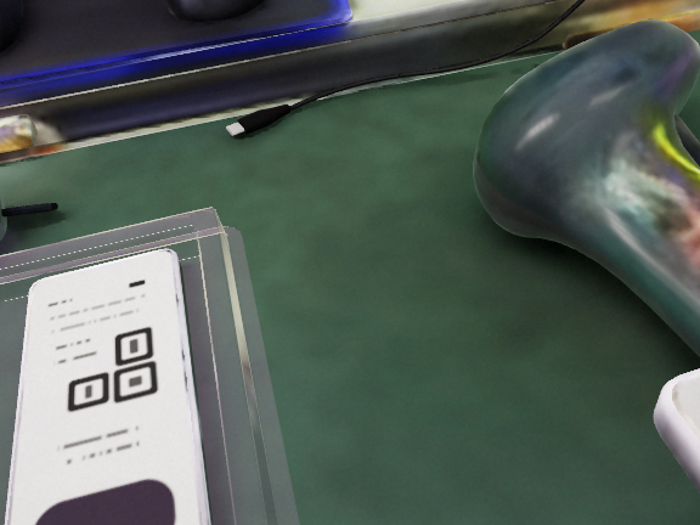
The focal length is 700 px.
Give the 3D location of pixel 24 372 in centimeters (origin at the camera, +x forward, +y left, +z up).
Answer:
(24.7, 11.8, -4.0)

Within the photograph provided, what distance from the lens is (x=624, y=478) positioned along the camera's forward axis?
0.718ft

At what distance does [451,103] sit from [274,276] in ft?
0.47

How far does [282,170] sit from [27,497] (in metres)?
0.19

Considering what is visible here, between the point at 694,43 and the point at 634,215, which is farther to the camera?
the point at 694,43

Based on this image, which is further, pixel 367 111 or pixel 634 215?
pixel 367 111

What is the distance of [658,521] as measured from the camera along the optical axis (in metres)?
0.21

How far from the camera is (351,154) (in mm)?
345

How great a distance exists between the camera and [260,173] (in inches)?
13.43

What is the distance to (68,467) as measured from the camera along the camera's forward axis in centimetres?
21.9

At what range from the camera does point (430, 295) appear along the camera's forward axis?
10.89 inches

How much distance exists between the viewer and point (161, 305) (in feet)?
0.87

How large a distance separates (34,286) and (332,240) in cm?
12.5

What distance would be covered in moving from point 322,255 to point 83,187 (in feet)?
0.45

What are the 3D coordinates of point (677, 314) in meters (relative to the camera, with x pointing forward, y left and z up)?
(0.227, -0.103, -0.016)

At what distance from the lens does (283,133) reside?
0.36 metres

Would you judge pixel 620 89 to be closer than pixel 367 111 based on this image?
Yes

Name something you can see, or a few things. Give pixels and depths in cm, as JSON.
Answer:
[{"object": "black cable plug", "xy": [266, 118], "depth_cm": 36.2}, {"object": "scanner", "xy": [622, 170], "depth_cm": 24.5}]
